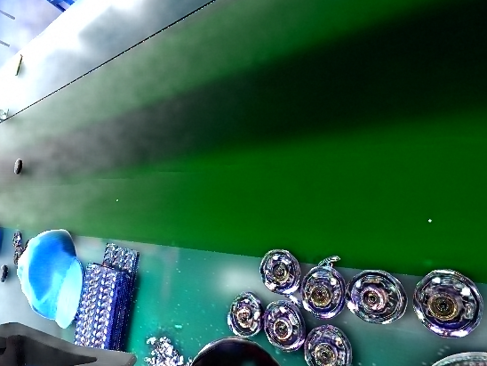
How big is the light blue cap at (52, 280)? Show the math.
Actual size ≈ 20.3 cm
Edges: (37, 236), (68, 326)
Apparent size = √((68 - 37)² + (326 - 236)²) = 95 px
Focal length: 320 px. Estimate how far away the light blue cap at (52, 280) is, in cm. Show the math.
Depth = focal length × actual size / apparent size = 320 × 20.3 / 95 = 68.4 cm
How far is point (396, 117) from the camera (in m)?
0.319
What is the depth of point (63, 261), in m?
0.674
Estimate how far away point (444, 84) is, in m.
0.297
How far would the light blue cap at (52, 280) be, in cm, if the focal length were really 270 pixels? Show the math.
Depth = focal length × actual size / apparent size = 270 × 20.3 / 95 = 57.7 cm
